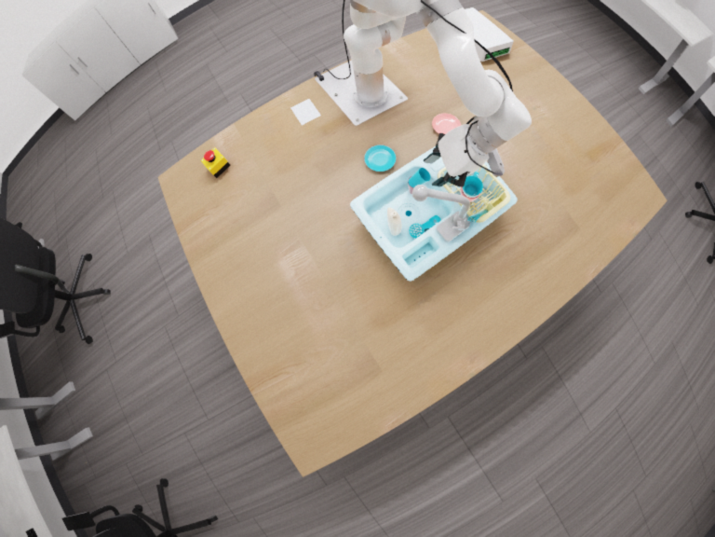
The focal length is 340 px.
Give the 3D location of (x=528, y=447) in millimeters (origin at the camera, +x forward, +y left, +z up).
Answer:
(1421, -875, -917)

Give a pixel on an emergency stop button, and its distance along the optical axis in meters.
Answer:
(212, 160), 1.026 meters

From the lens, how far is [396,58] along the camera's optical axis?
3.737ft

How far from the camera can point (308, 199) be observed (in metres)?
1.025

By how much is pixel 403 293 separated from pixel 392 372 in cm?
21.9

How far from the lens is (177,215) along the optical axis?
1065 millimetres

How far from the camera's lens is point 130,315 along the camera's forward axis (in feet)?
5.879

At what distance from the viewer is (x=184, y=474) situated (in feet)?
5.047

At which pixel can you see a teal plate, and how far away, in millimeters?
(379, 161), 1029 millimeters

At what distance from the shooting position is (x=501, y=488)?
138.3 centimetres

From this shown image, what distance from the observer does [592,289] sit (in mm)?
1570

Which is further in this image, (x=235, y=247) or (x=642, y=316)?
(x=642, y=316)

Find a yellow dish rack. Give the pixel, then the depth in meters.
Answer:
(505, 195), 0.858 meters

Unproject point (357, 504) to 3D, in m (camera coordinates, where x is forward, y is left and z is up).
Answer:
(1.438, -0.002, -1.198)

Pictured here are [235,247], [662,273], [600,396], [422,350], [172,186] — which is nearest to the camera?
[422,350]

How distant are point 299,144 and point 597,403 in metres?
1.915

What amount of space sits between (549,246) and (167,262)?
6.473 ft

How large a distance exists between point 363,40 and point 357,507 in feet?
6.414

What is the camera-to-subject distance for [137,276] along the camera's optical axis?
6.062 ft

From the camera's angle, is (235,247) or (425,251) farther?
(235,247)
